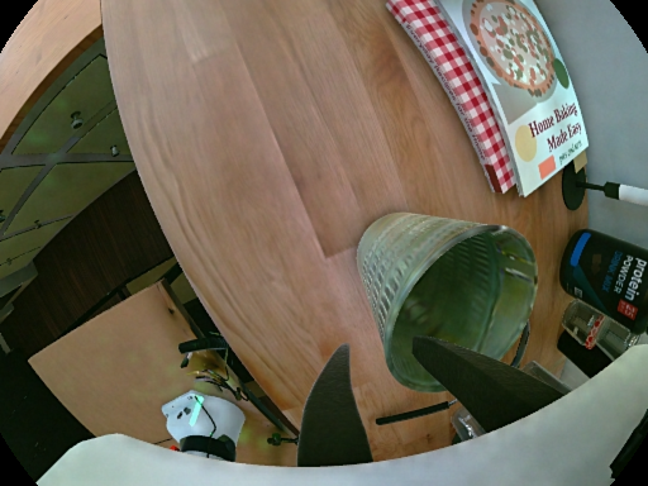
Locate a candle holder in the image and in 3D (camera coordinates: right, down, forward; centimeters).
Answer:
[571, 182], at (40.9, -9.9, 28.0)

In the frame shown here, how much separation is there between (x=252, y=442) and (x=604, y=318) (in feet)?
2.895

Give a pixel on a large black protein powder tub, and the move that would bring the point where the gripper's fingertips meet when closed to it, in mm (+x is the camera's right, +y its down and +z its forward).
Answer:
[608,262], offset (395, -33, 80)

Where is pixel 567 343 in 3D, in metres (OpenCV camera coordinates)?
(0.541, 0.223, 0.360)

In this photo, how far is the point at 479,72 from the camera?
204mm

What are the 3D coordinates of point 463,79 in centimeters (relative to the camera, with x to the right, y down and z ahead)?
(15.0, -17.6, 21.0)

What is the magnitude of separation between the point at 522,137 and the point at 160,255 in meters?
1.419

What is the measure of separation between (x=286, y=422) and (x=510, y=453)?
6.551 ft

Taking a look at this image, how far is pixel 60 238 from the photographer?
1.015 meters

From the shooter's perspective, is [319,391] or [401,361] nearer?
[319,391]

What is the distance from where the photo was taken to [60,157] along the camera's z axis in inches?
15.63

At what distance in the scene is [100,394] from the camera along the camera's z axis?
447mm

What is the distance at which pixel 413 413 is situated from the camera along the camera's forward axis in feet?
1.078

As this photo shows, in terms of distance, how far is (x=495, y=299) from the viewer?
0.184 m

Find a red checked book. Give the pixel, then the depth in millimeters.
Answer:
(465,94), 215 millimeters

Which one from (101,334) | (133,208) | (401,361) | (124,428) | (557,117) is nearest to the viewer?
(401,361)

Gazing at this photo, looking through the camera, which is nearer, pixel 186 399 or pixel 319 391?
pixel 319 391

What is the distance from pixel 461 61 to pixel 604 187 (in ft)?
0.983

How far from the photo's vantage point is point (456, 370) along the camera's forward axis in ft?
0.319

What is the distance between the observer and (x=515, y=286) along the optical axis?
16.2 cm
